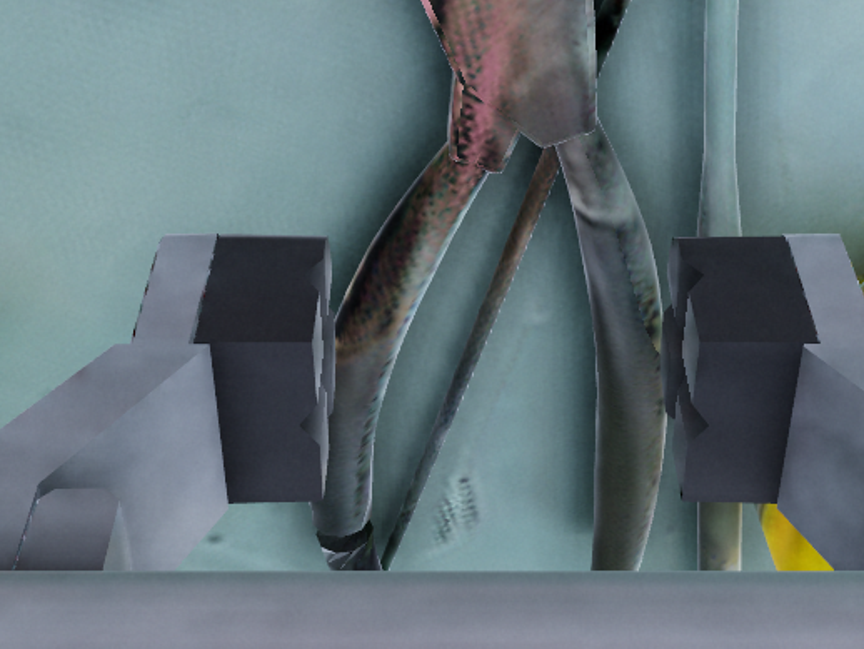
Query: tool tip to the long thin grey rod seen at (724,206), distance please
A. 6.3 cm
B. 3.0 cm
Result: A. 6.3 cm
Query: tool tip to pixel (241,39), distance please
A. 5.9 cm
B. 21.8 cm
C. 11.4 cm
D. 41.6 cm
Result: A. 5.9 cm
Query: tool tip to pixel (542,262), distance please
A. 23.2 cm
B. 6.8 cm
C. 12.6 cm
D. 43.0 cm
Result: B. 6.8 cm
